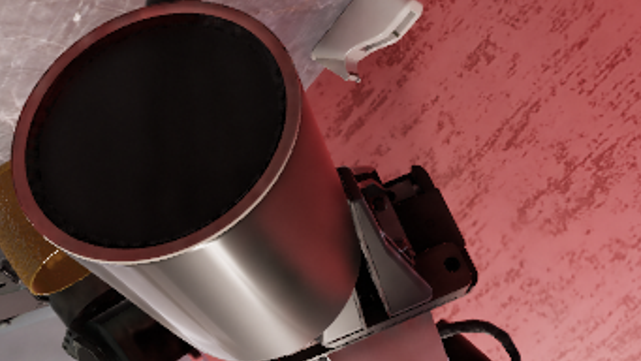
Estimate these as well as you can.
> What gripper opening do I need for the cup seen at column 247, row 213 (centimeters)?
7.7 cm
> Compare the depth of the cup seen at column 247, row 213 and the desk accessory. Which is farther?
The desk accessory
> Distance from the cup seen at column 247, row 213 to the desk accessory seen at column 378, row 23 (centimeters)?
55.0 cm
